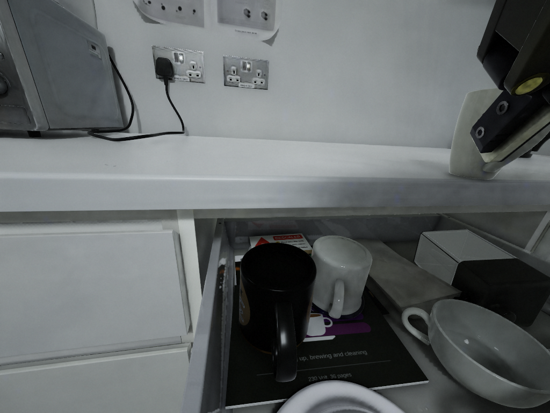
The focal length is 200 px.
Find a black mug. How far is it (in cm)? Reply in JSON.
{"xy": [271, 292], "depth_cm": 19.2}
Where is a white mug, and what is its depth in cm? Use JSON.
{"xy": [338, 270], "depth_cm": 25.0}
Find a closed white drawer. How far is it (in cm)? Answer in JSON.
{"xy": [111, 290], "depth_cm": 22.9}
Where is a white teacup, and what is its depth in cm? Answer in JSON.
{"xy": [508, 376], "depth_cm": 21.6}
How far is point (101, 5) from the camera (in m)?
0.54
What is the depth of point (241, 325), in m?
0.24
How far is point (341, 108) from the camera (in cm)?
75.0
